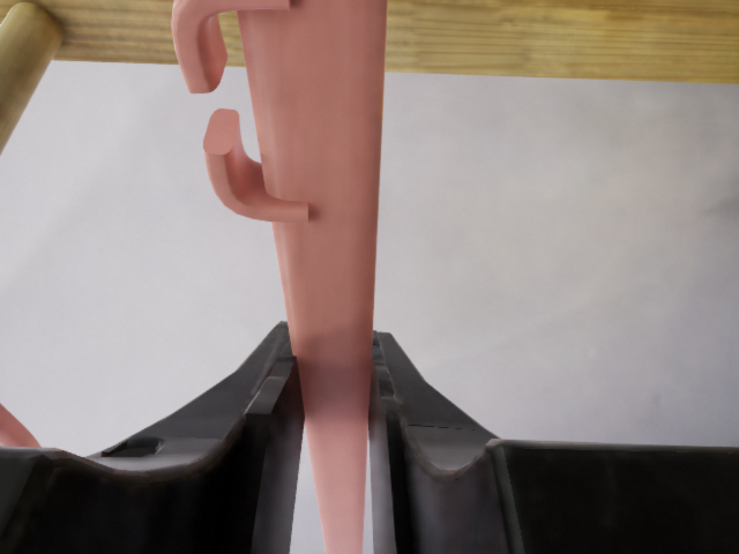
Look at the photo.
Question: Please identify which of the point at 565,1 and the point at 357,270 is nearest the camera.
Answer: The point at 357,270.

Question: Please identify which of the point at 373,253 and the point at 716,30 is nearest the camera.
Answer: The point at 373,253.

Question: Is it more than 0.05 m from the camera to the thick pink hanger near 323,188? Reply YES or NO.
Answer: YES.

Question: Find the distance between the point at 305,224 and the camera.
Answer: 0.086 m.

Question: Say how far the point at 373,253 is from the thick pink hanger near 323,188.
Answer: 0.017 m.

Question: What's the camera depth reading for the point at 211,178?
Answer: 0.077 m.

Question: How far back from the lens is the point at 259,416?
Answer: 0.088 m.

